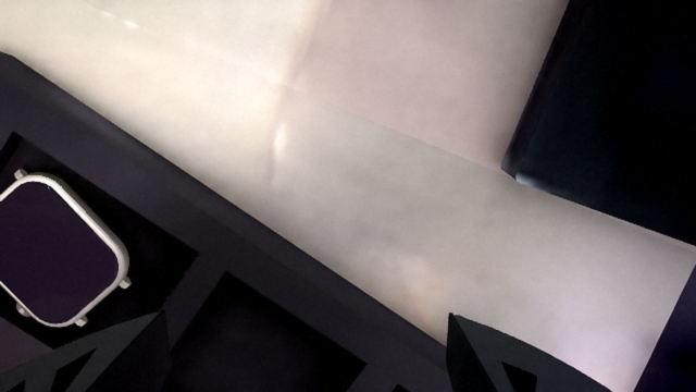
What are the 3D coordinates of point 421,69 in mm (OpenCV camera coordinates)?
(24, -42, 255)

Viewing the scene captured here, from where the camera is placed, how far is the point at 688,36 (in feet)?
0.814

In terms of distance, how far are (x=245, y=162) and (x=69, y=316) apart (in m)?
0.075

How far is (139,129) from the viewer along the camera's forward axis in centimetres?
25.8

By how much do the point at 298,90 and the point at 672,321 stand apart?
6.52 inches

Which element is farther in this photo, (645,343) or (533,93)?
(645,343)

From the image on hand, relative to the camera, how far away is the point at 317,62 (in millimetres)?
254

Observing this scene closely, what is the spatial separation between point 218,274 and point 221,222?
1.7 cm

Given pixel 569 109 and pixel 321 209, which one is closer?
pixel 569 109

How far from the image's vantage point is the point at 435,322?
0.897 ft

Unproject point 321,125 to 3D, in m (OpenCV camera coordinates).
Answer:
(-0.009, -0.024, 0.259)

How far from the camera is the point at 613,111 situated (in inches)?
9.94

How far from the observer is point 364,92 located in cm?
25.7

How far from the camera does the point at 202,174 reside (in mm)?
261

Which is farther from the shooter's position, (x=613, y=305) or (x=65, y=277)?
(x=613, y=305)

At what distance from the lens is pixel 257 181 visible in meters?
0.262

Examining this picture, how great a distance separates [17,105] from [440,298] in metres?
0.152
